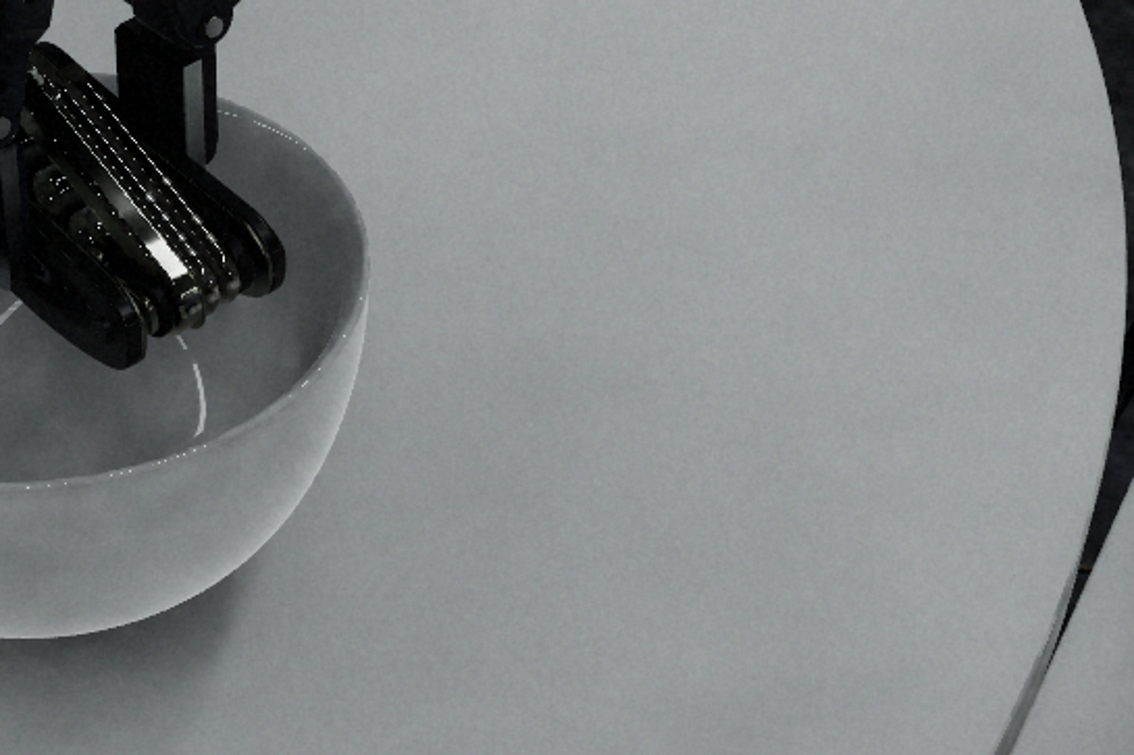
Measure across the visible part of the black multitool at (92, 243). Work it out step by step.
Real size ≈ 4.7 cm
Endpoints: (34, 314), (174, 145)
Apparent size = √((174 - 34)² + (314 - 145)²) = 219 px
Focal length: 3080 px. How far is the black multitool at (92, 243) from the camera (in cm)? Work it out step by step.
Depth = focal length · real size / apparent size = 3080 · 4.7 / 219 = 66.1 cm
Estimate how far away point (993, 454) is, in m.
0.739
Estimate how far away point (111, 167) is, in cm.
64.2
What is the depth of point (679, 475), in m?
0.736
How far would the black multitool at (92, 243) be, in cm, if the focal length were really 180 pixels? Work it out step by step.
Depth = focal length · real size / apparent size = 180 · 4.7 / 219 = 3.9 cm
